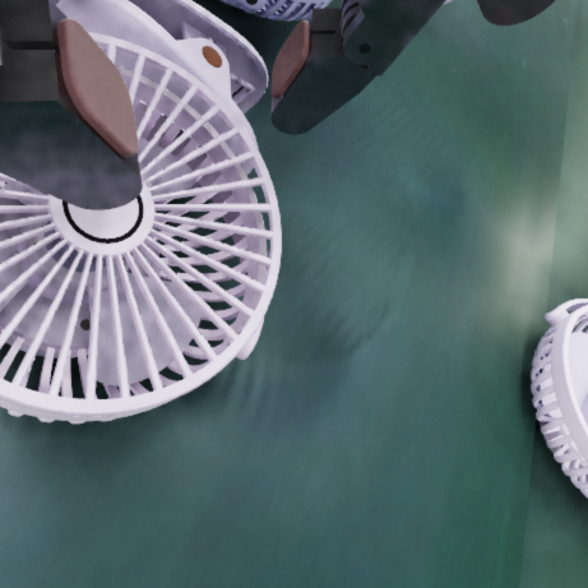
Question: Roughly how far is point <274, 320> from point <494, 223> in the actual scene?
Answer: 23.7 cm

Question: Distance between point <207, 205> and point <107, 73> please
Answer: 8.1 cm

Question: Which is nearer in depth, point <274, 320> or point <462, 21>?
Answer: point <274, 320>

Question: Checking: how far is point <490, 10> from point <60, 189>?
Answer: 11.6 cm

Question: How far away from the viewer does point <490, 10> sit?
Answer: 15.6 cm

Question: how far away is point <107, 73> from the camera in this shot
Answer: 17.9 cm

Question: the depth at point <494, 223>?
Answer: 51.4 cm

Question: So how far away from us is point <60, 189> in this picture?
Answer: 18.1 cm

